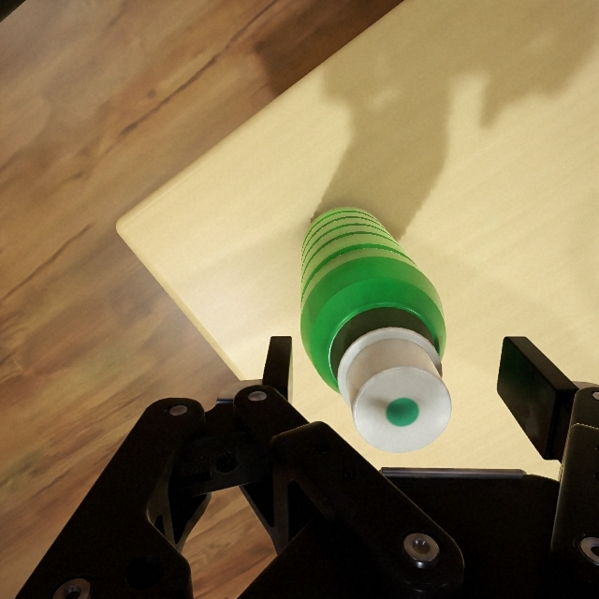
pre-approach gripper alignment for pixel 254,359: left by 72 millimeters, down by 94 millimeters
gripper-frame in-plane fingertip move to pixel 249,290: left by 74 millimeters, down by 37 millimeters
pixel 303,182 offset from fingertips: left by 34 millimeters, up by 42 millimeters, forward by 182 millimeters
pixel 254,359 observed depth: 373 millimeters
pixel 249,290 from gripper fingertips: 199 millimeters
